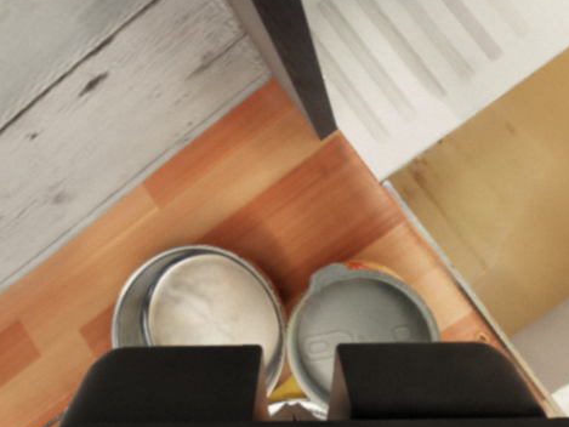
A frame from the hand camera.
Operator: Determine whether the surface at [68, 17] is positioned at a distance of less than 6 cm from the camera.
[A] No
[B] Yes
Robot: A
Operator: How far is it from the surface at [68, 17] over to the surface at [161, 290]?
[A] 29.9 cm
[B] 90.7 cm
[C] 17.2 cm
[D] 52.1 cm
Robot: C
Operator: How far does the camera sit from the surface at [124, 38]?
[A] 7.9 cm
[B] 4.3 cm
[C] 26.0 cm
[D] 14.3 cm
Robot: D
